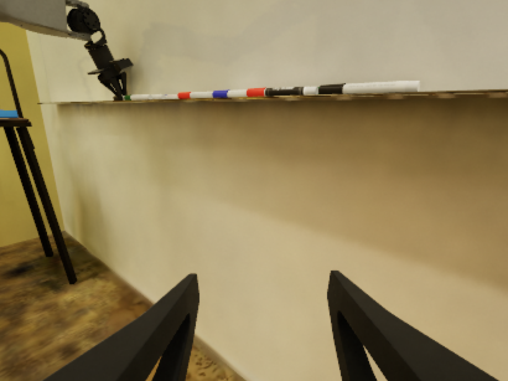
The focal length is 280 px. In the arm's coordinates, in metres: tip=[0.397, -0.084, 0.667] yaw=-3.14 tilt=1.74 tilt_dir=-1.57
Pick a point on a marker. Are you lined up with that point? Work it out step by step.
Marker: at (284, 91)
Going straight down, the gripper lands: below the image
Gap right in the image ~ 0.035 m
Gap up in the image ~ 0.402 m
Image right, in the arm's axes = (cos(yaw), sin(yaw)) = (cos(-3.14), sin(-3.14)) = (-1.000, -0.002)
Image up, in the arm's axes = (-sin(yaw), cos(yaw)) = (0.002, -1.000)
Move = gap right * image right + gap up * image up = 0.035 * (-1.000, -0.002) + 0.402 * (0.002, -1.000) = (-0.034, -0.402) m
Target = tip + move = (0.397, -0.084) + (-0.034, -0.402) = (0.363, -0.486) m
Length of the move = sqrt((-0.034)**2 + (-0.402)**2) = 0.403 m
Lined up (within 0.02 m)? 0.403 >= 0.02, so no
